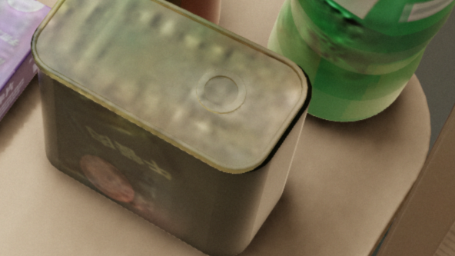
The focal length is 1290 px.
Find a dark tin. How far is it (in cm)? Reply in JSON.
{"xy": [239, 108], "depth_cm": 45.4}
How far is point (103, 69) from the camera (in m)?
0.461
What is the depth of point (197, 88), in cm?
45.7
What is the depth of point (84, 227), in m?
0.524
